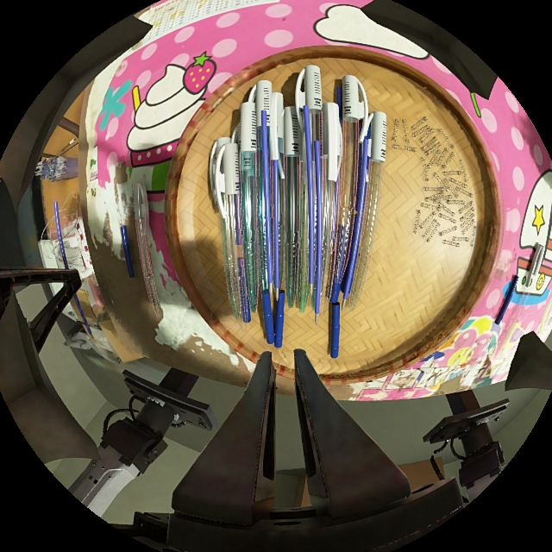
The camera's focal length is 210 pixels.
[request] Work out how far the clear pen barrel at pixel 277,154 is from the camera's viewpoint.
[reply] The clear pen barrel at pixel 277,154 lies at roughly 109 mm from the camera.
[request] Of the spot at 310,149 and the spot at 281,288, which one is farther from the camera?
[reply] Of the spot at 281,288 and the spot at 310,149, the one farther from the camera is the spot at 281,288.
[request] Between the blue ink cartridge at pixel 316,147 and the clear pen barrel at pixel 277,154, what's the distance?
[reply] The straight-line distance between the blue ink cartridge at pixel 316,147 and the clear pen barrel at pixel 277,154 is 25 mm.
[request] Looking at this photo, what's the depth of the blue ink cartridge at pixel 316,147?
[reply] By my estimate, the blue ink cartridge at pixel 316,147 is 97 mm from the camera.
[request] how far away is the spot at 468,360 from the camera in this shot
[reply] The spot at 468,360 has a depth from the camera of 155 mm.
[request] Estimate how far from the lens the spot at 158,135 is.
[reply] From where the picture was taken, the spot at 158,135 is about 127 mm away.
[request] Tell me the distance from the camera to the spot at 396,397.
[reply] The spot at 396,397 has a depth from the camera of 194 mm.
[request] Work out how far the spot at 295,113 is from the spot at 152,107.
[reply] The estimated distance from the spot at 152,107 to the spot at 295,113 is 133 mm.
